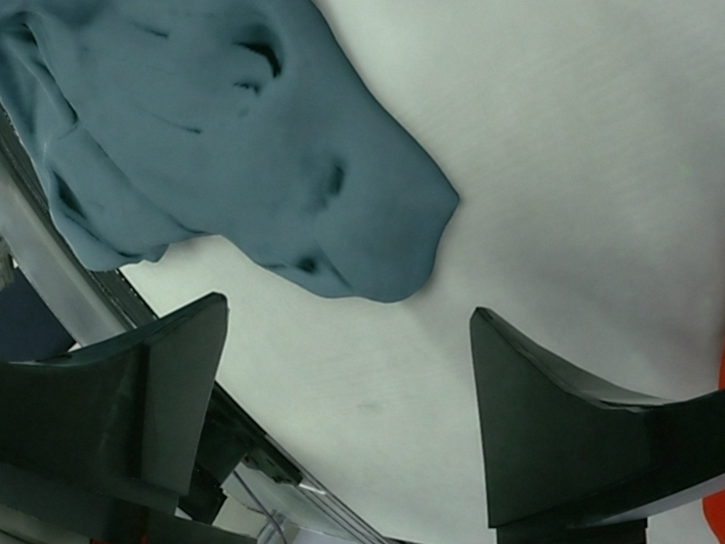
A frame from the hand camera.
Tell me the distance from the viewpoint to the surface at [100, 266]. Round it.
0.27 m.
Find the distance between the surface at [715, 203] and the camera. Round it.
0.11 m.
How much more depth does the surface at [464, 468] have than the surface at [545, 265]? Round it.
0.12 m.
